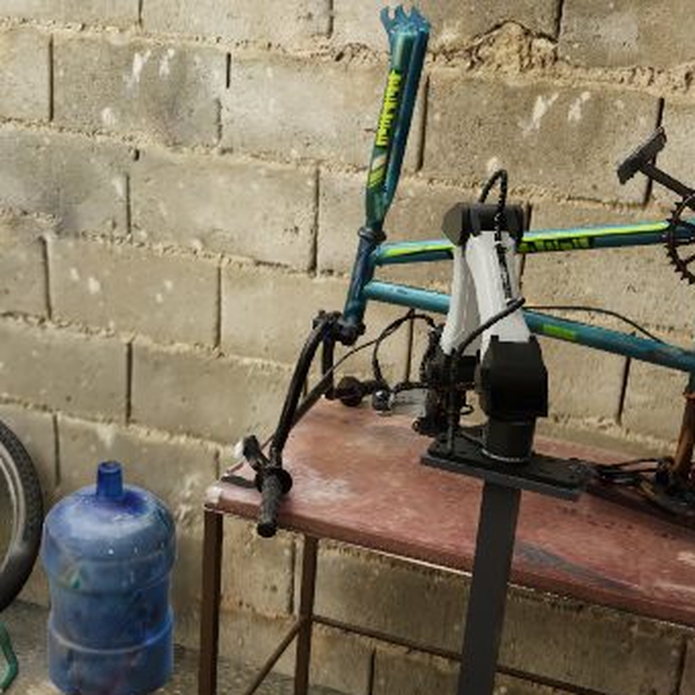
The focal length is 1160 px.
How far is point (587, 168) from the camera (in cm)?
206.3
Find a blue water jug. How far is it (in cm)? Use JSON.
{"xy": [95, 612], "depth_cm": 243.5}
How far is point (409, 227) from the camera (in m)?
2.226
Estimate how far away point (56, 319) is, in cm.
260.9
